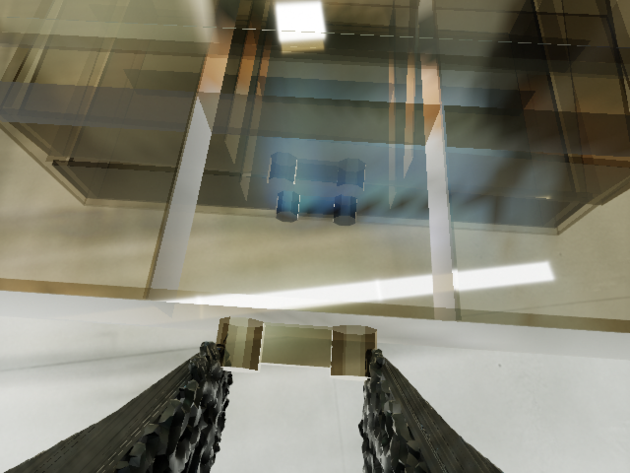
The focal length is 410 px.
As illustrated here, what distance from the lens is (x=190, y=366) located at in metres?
0.073

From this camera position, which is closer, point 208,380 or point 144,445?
point 144,445

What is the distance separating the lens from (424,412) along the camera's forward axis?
2.52 inches

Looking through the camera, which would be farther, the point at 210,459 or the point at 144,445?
the point at 210,459

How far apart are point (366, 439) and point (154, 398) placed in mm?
47

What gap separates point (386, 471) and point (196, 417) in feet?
0.109

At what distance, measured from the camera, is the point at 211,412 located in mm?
83

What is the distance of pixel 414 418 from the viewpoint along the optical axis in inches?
2.45

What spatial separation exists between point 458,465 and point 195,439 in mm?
45

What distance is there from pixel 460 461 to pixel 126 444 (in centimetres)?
4.2

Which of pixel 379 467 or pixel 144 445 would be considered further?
pixel 379 467

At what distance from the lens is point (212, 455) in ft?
0.272

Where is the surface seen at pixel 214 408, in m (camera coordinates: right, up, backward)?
(-0.021, -0.036, -0.084)

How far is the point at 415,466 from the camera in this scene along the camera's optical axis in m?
0.051

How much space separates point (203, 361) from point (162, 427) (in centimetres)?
1.8

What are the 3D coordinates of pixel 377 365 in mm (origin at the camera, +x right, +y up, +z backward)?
(13, -26, -82)

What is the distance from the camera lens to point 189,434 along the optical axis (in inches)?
2.69

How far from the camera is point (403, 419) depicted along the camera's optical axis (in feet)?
0.203

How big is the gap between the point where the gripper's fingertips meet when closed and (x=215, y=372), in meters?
0.020

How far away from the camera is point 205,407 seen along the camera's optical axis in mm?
77

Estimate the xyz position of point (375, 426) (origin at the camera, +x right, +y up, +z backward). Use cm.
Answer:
(1.1, -3.5, -7.6)

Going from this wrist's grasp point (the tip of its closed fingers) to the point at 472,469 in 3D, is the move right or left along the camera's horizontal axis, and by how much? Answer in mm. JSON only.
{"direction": "right", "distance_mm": 24}

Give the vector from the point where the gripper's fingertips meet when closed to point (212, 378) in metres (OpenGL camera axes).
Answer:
(-0.017, 0.002, 0.012)

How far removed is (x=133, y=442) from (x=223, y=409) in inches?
1.75
